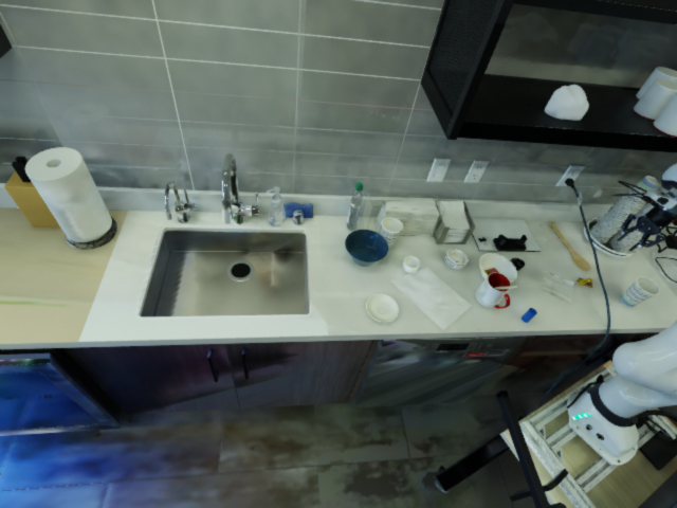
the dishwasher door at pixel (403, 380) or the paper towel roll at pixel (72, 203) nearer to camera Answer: That's the paper towel roll.
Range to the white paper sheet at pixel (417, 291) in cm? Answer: I'd say 145 cm.
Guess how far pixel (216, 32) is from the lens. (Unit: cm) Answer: I'd say 108 cm.
